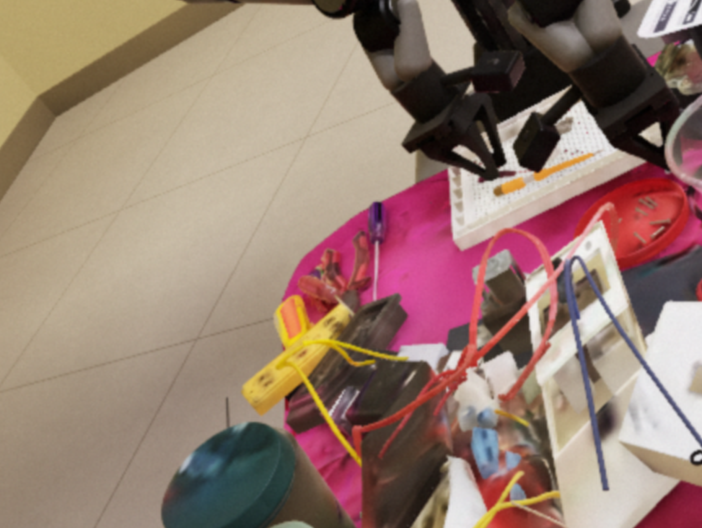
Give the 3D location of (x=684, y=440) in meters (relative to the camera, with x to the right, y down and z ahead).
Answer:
(0.197, 0.104, 0.628)

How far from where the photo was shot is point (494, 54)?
105.9 cm

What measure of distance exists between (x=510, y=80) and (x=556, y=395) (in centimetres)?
34.7

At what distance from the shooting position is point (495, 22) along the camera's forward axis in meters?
1.416

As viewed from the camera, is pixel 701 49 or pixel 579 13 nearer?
pixel 579 13

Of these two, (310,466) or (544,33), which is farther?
(544,33)

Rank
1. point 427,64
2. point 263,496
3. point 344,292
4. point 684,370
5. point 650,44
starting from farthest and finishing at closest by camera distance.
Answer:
1. point 650,44
2. point 344,292
3. point 427,64
4. point 263,496
5. point 684,370

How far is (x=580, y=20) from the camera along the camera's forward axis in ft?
2.998

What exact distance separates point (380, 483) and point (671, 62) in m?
0.521

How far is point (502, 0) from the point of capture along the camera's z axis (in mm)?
1399

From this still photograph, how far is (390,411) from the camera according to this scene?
0.856m

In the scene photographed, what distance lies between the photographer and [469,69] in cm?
106.5

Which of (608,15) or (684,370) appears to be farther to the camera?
(608,15)

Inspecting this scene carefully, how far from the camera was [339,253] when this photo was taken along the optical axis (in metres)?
1.233

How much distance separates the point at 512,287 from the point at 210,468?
29.2cm

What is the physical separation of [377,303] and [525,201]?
18.3 centimetres

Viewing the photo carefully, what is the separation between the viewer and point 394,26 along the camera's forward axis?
1.074 metres

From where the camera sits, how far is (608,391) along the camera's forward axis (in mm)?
795

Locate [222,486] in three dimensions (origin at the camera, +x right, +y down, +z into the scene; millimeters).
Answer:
(-96, 166, 789)

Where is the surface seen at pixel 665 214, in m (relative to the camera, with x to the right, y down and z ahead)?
(0.279, -0.044, 0.946)

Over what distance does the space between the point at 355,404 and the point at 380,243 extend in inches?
11.56

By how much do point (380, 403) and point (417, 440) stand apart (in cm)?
12.6

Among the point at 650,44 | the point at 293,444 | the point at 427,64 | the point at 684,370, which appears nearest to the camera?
the point at 684,370
